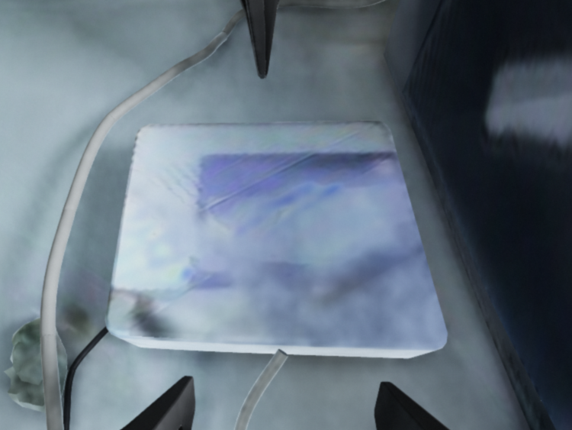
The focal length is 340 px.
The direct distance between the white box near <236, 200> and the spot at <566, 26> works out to thirteen centimetres.
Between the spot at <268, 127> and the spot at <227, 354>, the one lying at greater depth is the spot at <268, 127>.
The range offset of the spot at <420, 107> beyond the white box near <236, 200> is five centimetres.
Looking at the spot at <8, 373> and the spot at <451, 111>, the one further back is the spot at <451, 111>.
